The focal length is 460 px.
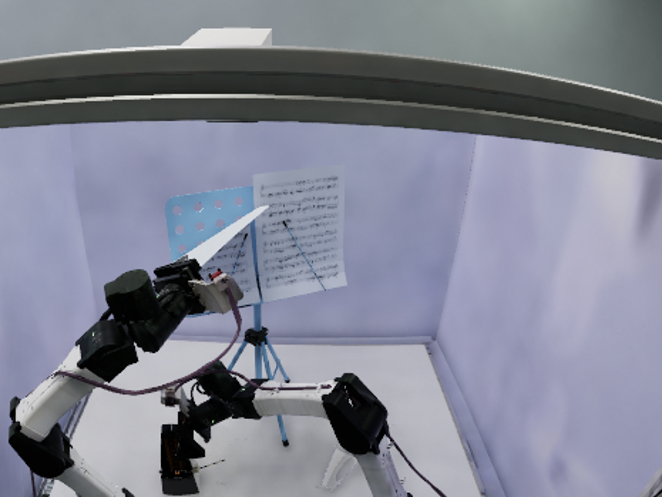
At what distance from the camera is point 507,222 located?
1.161 m

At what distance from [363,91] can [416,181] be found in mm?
1198

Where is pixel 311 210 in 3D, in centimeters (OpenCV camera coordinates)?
(-4.4, -8.5, 102.2)

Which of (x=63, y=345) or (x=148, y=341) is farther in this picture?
(x=63, y=345)

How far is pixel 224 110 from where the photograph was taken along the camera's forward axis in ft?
0.756

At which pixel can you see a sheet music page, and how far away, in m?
[308, 212], 1.022 m

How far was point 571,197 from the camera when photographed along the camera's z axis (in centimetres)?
87.2

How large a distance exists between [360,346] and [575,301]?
87.9 cm

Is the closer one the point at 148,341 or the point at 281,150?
the point at 148,341

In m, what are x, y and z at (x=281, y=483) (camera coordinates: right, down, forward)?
(-0.122, 0.591, 1.061)

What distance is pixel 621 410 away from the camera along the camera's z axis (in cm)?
67.4

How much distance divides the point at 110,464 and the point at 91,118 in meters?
1.124

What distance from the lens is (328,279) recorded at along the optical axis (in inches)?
43.17

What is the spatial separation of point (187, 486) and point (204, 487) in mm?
56

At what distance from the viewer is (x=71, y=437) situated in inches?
43.27

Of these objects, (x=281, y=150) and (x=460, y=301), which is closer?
(x=281, y=150)

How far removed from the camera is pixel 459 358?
145.3 cm

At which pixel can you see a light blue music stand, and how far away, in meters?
(188, 200), 0.897 meters

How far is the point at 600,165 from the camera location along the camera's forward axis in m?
0.772
